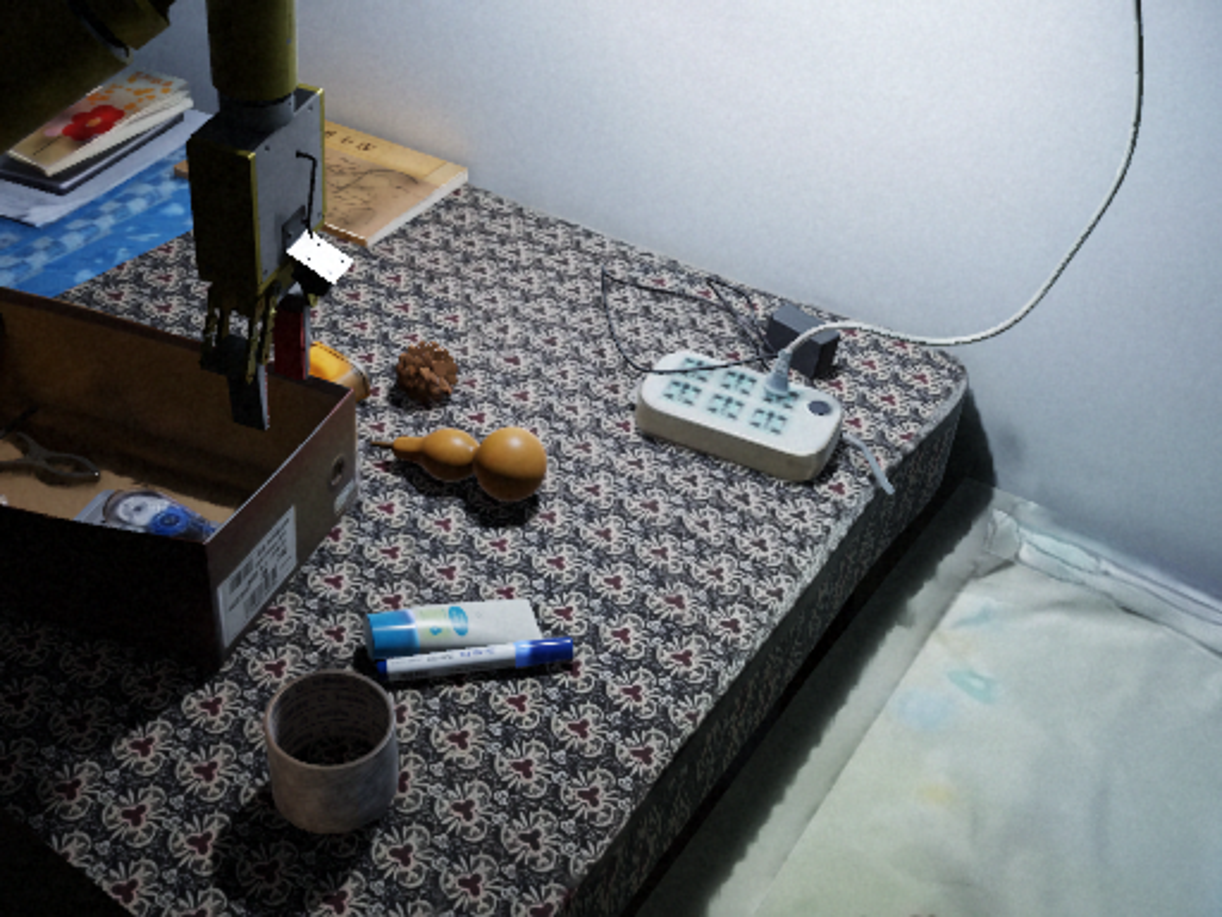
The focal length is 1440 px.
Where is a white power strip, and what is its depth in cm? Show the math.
Position in the image: (784, 450)
Opposite edges: (641, 384), (835, 445)
Apparent size = √((835 - 641)² + (445 - 384)²) = 203 px
True size ≈ 17.0 cm
Depth = focal length · true size / apparent size = 1440 · 17.0 / 203 = 120.6 cm
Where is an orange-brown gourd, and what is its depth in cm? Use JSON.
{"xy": [495, 466], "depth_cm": 109.4}
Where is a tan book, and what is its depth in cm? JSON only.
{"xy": [378, 177], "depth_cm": 149.6}
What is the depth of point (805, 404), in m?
1.206
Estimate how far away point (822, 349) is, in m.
1.265
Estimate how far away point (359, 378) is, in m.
1.198
